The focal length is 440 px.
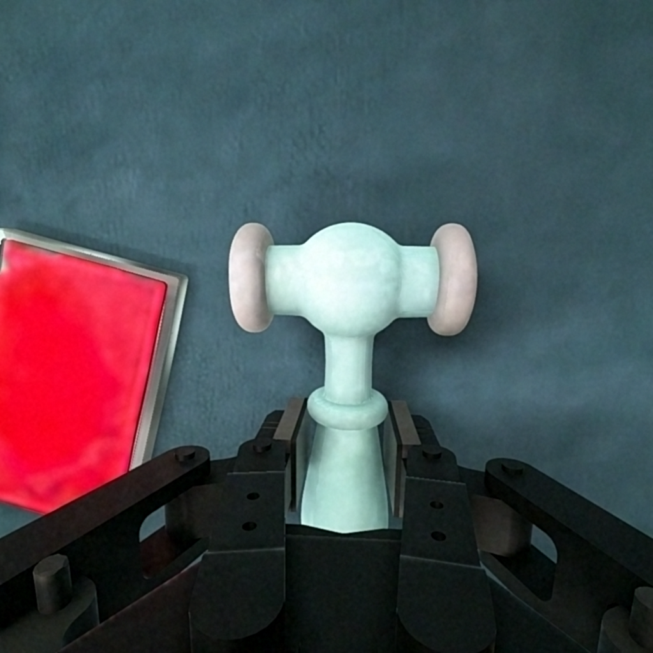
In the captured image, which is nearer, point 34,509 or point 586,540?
point 586,540

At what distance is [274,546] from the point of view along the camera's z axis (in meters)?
0.070

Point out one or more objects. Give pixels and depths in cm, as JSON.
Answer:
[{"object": "toy hammer", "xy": [388, 283], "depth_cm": 12.3}]

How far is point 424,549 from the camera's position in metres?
0.070

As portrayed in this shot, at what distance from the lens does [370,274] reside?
0.121m

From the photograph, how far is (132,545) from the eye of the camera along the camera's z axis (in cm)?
9.0

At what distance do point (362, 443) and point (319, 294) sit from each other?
0.168ft

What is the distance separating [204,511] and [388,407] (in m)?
0.066

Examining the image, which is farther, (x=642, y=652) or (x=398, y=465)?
(x=398, y=465)

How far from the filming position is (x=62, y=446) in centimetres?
19.1

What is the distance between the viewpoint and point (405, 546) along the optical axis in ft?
0.231

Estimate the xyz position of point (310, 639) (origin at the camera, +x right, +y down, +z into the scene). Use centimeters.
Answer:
(-0.2, 4.3, 6.1)

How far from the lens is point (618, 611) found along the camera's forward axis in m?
0.074

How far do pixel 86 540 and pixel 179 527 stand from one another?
29 millimetres

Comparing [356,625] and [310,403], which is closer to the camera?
[356,625]

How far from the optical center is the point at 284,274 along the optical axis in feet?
0.425

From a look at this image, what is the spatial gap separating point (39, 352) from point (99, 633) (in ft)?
0.510

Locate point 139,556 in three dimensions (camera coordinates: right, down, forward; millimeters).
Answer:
(-39, 48, 92)
